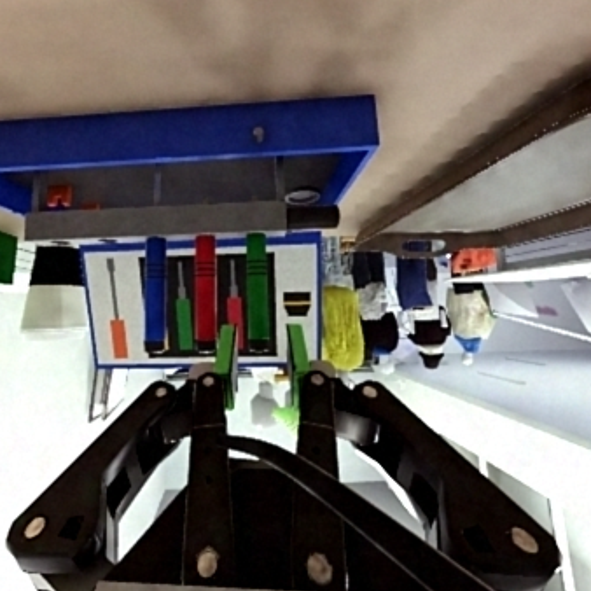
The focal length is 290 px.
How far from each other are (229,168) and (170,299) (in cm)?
19.7

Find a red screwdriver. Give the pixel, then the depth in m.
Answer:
(201, 333), 0.174 m

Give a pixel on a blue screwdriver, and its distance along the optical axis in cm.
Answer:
(158,263), 17.1 cm

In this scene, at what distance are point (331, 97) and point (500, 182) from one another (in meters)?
0.255

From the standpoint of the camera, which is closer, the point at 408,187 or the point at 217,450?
the point at 217,450

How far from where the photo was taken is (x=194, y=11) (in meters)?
0.108

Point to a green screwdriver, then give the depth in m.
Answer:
(259, 273), 0.179 m

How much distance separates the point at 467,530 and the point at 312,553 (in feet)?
0.131

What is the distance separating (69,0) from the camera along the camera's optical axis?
9.1 cm

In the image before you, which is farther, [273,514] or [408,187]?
[408,187]

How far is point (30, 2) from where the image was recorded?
88 millimetres

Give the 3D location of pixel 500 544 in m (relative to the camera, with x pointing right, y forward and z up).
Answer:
(0.044, 0.083, -0.055)

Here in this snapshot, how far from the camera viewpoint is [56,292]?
0.361m

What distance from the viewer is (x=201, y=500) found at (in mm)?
78

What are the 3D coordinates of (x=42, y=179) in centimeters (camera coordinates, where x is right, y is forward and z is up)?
(-18.1, 16.3, 8.4)

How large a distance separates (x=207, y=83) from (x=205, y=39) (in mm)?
28

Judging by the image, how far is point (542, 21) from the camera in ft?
0.490

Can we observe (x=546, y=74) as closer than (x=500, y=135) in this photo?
Yes

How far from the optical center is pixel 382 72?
16.4 cm

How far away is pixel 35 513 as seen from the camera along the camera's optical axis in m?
0.071
